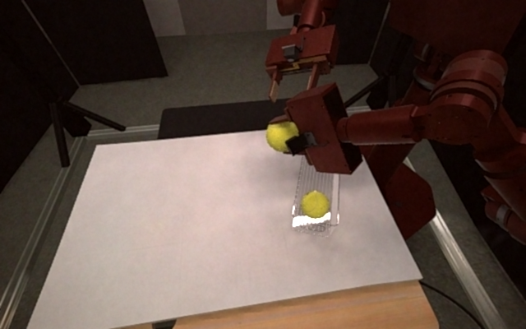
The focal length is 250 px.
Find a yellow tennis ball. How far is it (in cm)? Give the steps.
Pixel: (312, 207)
Edge pixels: (304, 194), (325, 215)
Size in pixels = sqrt((325 - 304)^2 + (215 - 194)^2) = 30 px
Physical size ≈ 6.5 cm
Depth = focal length * physical size / size in pixels = 250 * 6.5 / 30 = 54.2 cm
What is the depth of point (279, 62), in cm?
52.5
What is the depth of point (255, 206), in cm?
63.6
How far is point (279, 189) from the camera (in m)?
0.668
